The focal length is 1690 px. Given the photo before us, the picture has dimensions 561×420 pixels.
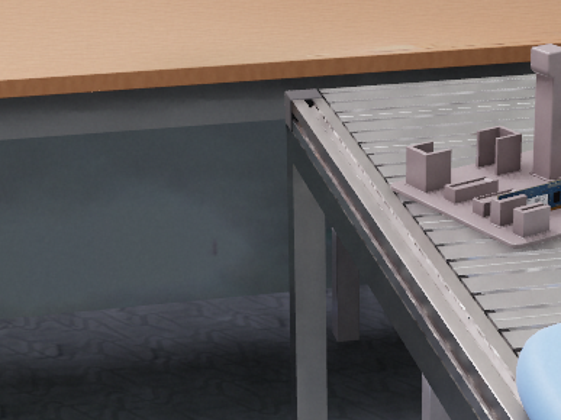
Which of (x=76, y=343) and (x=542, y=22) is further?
(x=76, y=343)

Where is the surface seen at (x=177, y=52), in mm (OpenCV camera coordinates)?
(-143, -219, 2363)

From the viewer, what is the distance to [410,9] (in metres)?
2.58

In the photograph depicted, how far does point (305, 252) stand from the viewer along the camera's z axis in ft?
7.02

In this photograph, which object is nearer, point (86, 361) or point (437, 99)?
point (437, 99)

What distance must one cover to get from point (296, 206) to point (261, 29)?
0.45 m

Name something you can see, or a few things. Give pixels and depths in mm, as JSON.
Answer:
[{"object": "grey parts holder", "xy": [473, 204], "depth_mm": 1670}]

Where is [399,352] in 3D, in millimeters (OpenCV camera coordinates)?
(224, 269, 3179)

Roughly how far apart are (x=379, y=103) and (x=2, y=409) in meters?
1.23

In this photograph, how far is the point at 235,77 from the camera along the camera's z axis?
2.31 metres

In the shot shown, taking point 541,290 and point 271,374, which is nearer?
point 541,290

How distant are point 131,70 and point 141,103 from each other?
0.05m

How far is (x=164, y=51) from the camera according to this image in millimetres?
2371

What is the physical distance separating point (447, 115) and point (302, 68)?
0.37 m

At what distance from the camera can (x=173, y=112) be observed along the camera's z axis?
2.33m

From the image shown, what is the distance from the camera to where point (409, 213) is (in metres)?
1.70

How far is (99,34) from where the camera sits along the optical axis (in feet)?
8.09

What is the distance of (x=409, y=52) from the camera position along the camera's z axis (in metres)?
2.35
